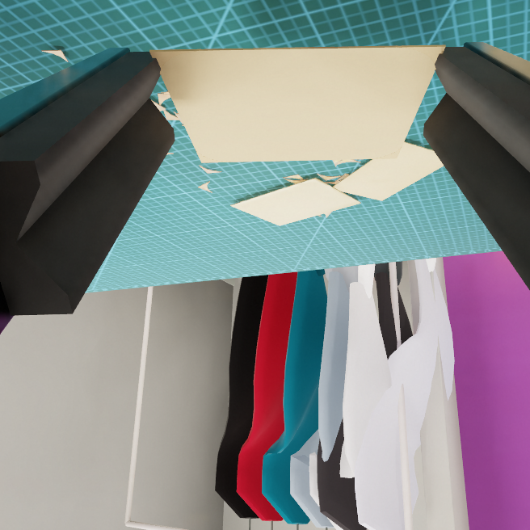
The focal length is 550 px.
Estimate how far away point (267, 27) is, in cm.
16.4
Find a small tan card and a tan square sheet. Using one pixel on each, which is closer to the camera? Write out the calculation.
Small tan card: at (309, 191), depth ≈ 27.0 cm
Tan square sheet: at (242, 105), depth ≈ 13.2 cm
Depths: 13.2 < 27.0
Closer: tan square sheet
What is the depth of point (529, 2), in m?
0.156
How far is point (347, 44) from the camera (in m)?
0.172
